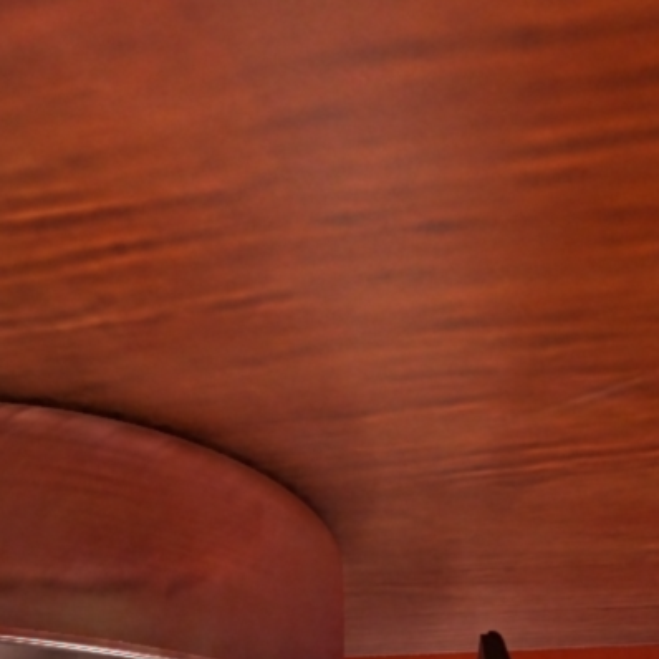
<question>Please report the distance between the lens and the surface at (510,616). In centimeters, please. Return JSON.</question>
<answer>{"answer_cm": 14.3}</answer>
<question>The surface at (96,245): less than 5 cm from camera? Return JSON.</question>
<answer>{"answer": false}</answer>
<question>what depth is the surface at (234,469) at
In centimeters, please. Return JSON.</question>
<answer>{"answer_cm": 8.9}</answer>
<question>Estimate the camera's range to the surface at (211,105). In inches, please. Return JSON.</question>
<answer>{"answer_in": 2.1}</answer>
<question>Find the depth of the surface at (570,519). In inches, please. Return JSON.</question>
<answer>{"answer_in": 4.1}</answer>
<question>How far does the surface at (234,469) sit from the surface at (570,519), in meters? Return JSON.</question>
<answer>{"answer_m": 0.055}</answer>
